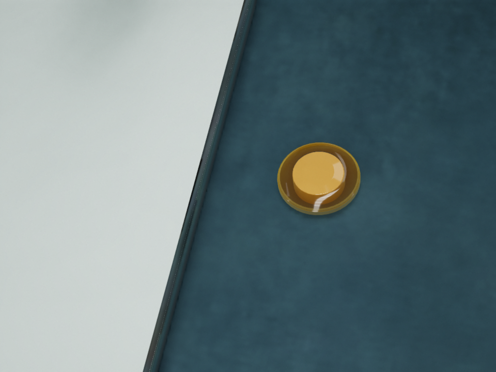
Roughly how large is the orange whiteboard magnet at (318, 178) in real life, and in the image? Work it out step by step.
True size ≈ 3.0 cm
Edge pixels: (277, 178), (360, 178)
Apparent size = 360 - 277 = 83 px
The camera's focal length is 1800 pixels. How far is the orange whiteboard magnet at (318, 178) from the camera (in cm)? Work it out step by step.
Depth = focal length * true size / apparent size = 1800 * 3.0 / 83 = 65.1 cm
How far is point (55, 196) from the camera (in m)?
0.654
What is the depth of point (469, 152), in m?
0.659
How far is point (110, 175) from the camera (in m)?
0.657
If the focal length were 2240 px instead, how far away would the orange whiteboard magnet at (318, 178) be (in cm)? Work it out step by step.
Depth = focal length * true size / apparent size = 2240 * 3.0 / 83 = 81.0 cm
